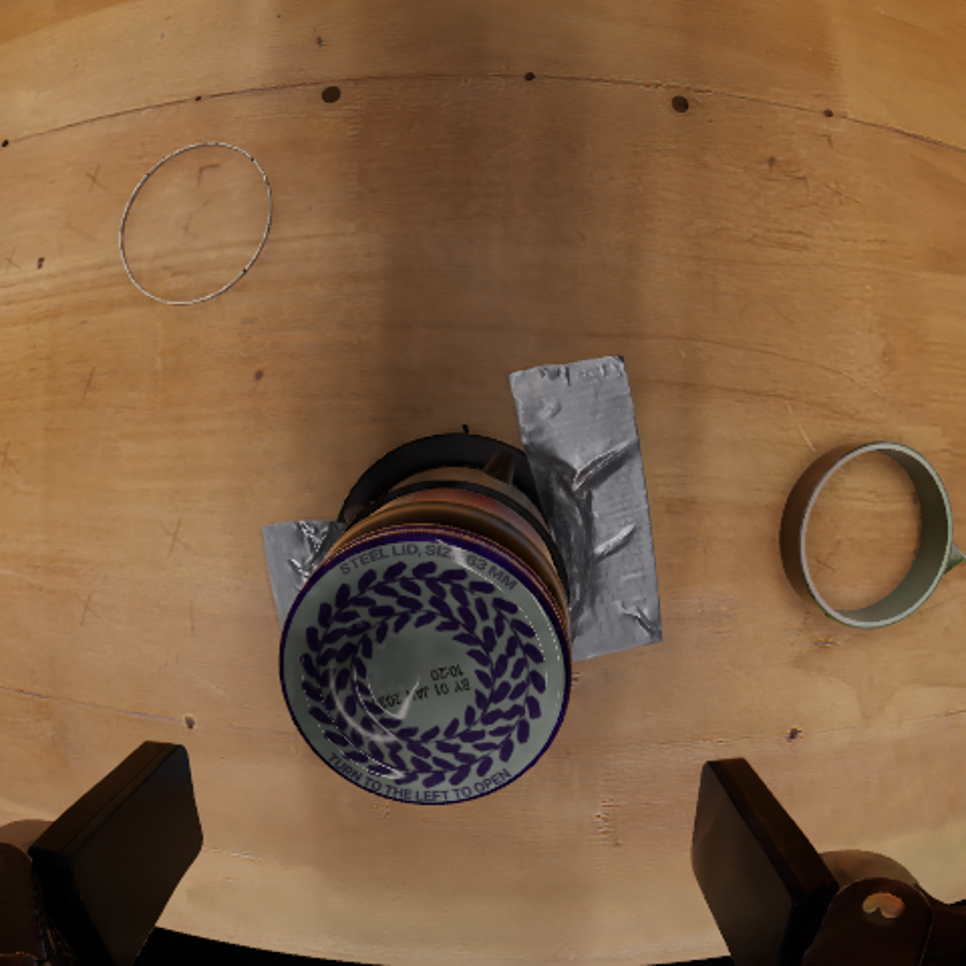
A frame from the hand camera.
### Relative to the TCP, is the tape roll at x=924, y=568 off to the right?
Yep.

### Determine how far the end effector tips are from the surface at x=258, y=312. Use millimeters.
221mm.

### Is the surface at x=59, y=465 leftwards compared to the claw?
Yep.

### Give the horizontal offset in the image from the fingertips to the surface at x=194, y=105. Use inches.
5.4in left.

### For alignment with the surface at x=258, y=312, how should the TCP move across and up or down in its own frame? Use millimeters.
94mm left; 113mm up.

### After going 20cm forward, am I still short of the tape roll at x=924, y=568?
Nope.

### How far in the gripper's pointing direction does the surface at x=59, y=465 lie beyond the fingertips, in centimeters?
16.5cm.

